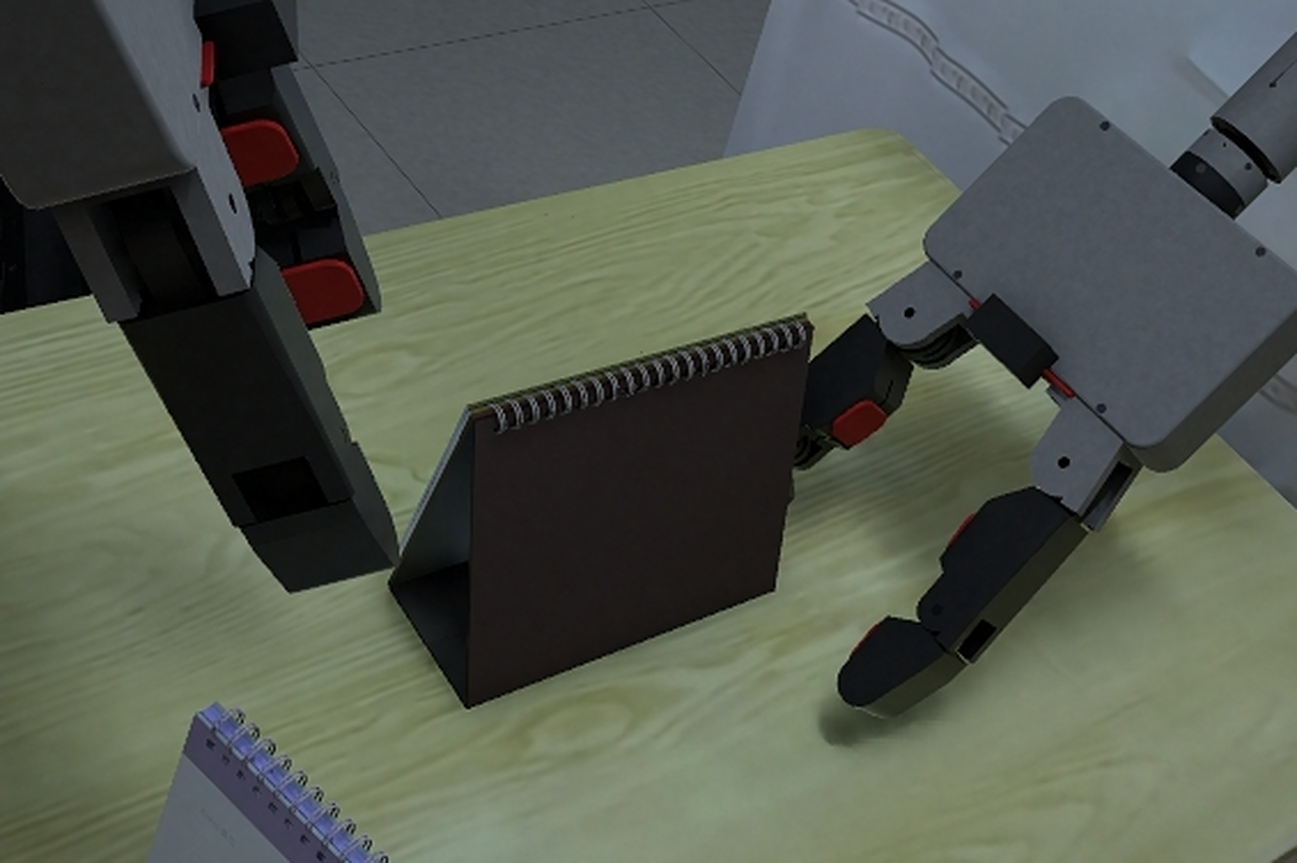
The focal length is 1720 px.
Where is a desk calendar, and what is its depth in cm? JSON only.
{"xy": [554, 492], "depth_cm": 79.6}
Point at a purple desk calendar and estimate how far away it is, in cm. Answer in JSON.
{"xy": [216, 841], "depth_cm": 62.0}
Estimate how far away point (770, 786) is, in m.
0.850
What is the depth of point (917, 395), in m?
1.088
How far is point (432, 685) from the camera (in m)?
0.841
